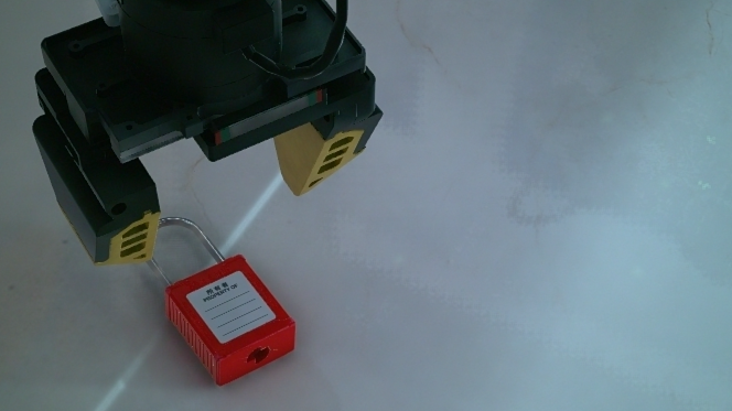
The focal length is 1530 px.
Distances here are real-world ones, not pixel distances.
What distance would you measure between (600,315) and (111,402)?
220 mm

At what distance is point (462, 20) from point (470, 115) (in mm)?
72

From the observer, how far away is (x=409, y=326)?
0.681m

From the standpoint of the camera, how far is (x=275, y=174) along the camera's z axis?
73.8cm

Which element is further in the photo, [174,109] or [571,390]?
[571,390]

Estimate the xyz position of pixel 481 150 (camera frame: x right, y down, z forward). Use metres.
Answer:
(0.057, -0.027, 0.757)

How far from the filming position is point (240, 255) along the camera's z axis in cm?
67.6

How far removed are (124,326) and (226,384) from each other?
0.054 m

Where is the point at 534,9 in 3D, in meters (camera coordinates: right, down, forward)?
(0.091, -0.106, 0.832)

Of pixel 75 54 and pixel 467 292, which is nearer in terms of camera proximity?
pixel 75 54

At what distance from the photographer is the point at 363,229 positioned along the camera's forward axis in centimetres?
71.8

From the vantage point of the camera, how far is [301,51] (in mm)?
564

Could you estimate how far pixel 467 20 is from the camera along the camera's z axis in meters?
0.822

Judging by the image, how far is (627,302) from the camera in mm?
698

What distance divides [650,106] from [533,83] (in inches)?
2.42

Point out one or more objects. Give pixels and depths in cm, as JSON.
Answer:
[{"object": "red padlock", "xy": [213, 298], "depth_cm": 65.9}]

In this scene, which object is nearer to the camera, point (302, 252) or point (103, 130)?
point (103, 130)

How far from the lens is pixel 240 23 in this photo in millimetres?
507
